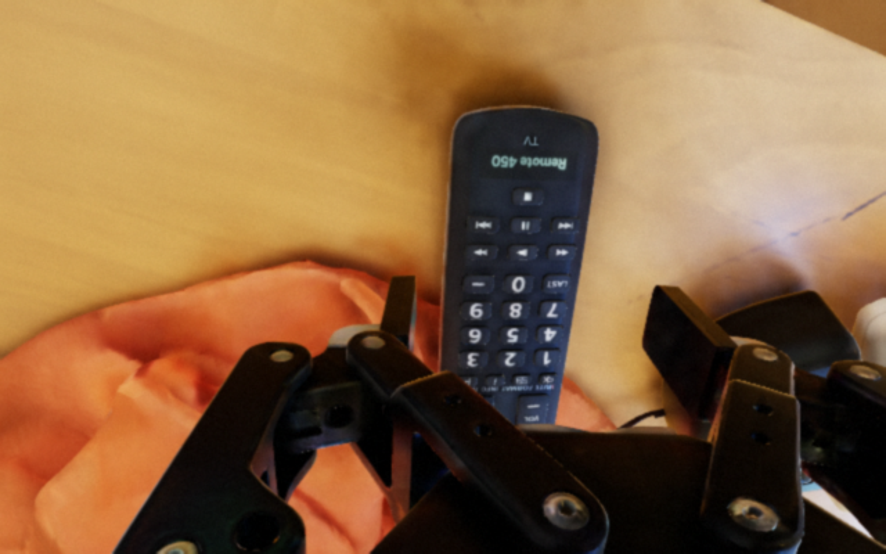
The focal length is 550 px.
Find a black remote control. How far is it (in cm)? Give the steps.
Location: (503, 255)
Edges: (443, 253), (579, 273)
Apparent size = √((579 - 443)² + (273 - 253)²) = 137 px
Actual size ≈ 5.1 cm
Depth = focal length · actual size / apparent size = 550 · 5.1 / 137 = 20.5 cm
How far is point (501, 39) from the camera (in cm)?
17.8
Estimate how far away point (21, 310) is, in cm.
23.9
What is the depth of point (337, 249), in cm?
22.3
